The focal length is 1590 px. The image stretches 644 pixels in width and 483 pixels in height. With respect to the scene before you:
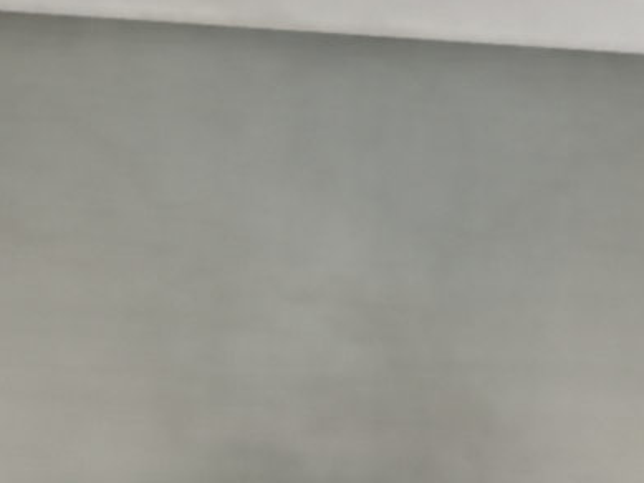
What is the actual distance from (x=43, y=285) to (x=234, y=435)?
5.1cm

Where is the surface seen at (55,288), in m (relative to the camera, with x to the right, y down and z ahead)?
(-0.034, 0.006, 0.208)

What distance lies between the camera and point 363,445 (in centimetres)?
24.8

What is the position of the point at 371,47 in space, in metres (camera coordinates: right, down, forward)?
(0.005, -0.020, 0.162)

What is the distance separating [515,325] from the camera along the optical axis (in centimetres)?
21.3

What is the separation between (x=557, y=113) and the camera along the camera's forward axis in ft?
0.561

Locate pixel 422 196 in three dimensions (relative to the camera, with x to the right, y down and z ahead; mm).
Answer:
(12, -5, 186)

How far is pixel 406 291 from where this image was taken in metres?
0.206

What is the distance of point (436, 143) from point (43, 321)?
0.067 m

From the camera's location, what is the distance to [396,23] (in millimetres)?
142

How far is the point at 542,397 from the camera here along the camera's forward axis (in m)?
0.232

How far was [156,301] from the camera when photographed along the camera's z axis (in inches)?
8.27

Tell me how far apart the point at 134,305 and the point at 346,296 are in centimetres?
2.8

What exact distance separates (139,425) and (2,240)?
0.181ft

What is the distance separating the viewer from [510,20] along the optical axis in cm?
14.1

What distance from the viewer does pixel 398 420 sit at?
0.788 ft
